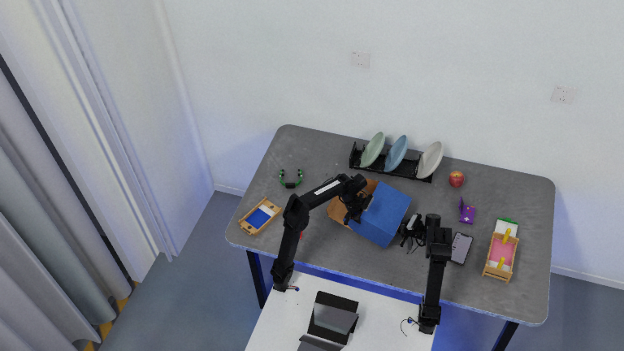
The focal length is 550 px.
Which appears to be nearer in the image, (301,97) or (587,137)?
(587,137)

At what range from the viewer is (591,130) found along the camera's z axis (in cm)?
230.7

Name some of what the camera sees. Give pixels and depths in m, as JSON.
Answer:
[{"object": "phone", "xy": [459, 246], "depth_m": 2.345}, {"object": "black plate rack", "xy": [406, 171], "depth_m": 2.623}, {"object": "blue plate", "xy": [398, 153], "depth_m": 2.604}, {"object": "off-white plate", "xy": [425, 168], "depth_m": 2.593}, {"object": "green plate", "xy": [377, 144], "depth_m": 2.641}, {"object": "bed", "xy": [503, 231], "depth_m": 2.372}]

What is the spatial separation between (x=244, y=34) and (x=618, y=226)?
6.612 feet

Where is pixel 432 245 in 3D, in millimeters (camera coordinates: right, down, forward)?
(420, 245, 1914)

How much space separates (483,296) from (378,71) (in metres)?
1.052

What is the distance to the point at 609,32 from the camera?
6.457ft

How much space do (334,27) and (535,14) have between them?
0.791 meters

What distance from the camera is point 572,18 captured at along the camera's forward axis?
1.974 metres

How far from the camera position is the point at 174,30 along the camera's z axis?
2645 mm

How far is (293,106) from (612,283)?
6.514 ft

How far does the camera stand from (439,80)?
2.368 meters

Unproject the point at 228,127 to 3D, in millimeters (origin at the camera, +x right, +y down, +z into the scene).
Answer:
(-465, -265, 3069)

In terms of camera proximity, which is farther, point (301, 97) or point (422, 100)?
point (301, 97)

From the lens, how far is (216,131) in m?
3.126

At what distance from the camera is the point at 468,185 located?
256.7 centimetres

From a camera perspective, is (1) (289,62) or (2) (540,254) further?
(1) (289,62)

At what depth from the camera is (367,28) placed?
7.499ft
